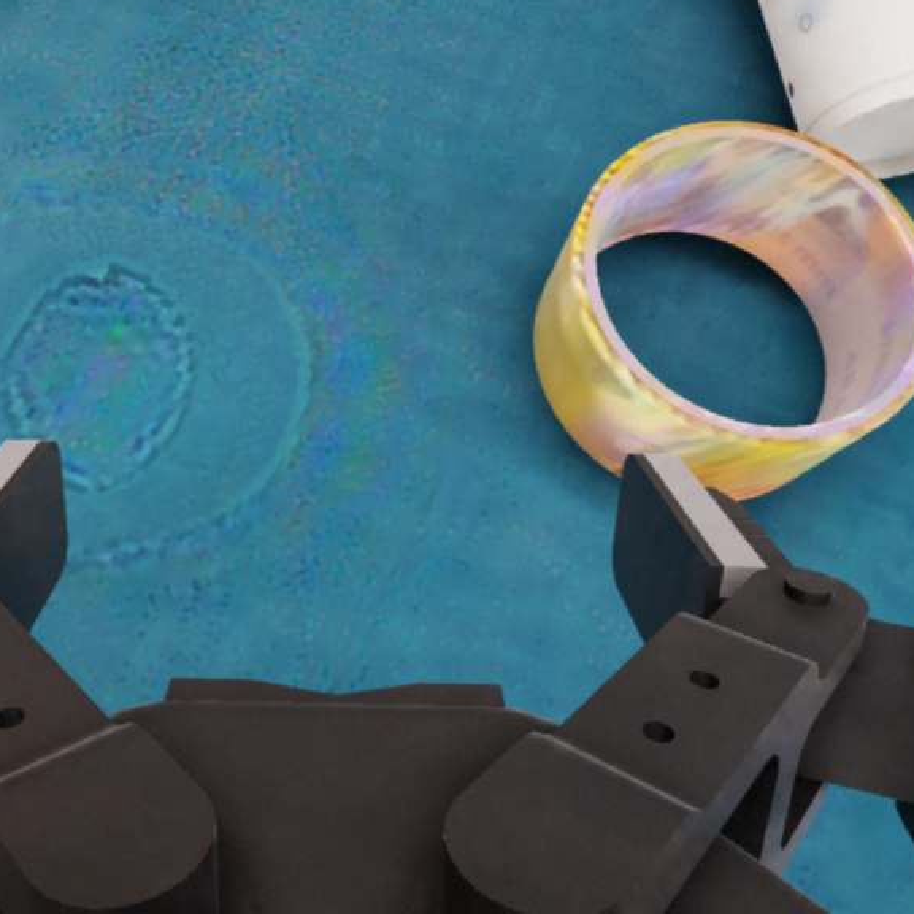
For alignment with the surface at [770, 229], how much vertical motion in the tool frame does the gripper need? Answer in a sentence.
Moving 18 millimetres up aligns it.
Which way is the yellow tape roll at [873, 340], left or right of the gripper jaws? Tell me briefly.
Right, I think.
How far left or right of the fingertips is the surface at [770, 229]? Tell me briefly.
121 millimetres right, approximately.
Compute the lateral displacement of the surface at [556, 351] from the center of the fingertips. Tell me briefly.
Around 55 millimetres right.
What's the approach distance from the fingertips to the yellow tape roll at [873, 340]? Tell me briefly.
The yellow tape roll at [873, 340]: 105 millimetres.
